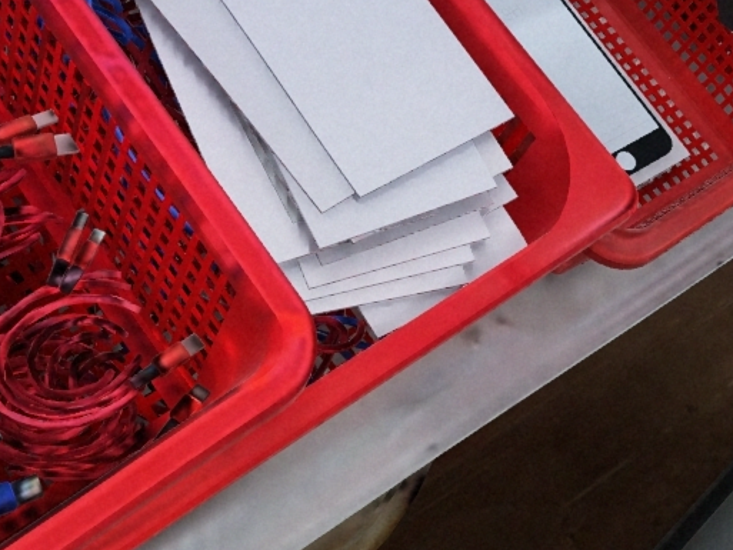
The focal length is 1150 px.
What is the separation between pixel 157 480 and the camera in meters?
0.326

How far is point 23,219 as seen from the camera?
0.405 m

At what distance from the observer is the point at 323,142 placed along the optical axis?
0.447 meters

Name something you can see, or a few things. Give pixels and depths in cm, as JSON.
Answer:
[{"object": "white sleeve", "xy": [366, 102], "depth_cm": 46.0}]

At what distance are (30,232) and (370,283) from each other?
12.7cm

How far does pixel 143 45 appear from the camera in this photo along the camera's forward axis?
0.484 metres

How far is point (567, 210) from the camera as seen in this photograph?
45.4cm

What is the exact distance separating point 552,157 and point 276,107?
11.9cm

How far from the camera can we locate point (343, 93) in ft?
1.504

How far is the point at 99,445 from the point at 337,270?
113 mm

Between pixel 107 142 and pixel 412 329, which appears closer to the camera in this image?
pixel 107 142

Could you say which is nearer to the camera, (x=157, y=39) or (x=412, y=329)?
(x=412, y=329)

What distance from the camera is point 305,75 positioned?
0.458m

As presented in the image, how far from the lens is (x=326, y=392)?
1.304ft

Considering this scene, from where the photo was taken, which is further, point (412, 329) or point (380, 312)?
point (380, 312)

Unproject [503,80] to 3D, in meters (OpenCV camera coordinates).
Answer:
(0.058, -0.082, 0.485)

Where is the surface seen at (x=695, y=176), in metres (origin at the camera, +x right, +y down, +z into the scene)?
(0.187, -0.056, 0.646)

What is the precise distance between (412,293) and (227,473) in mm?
116
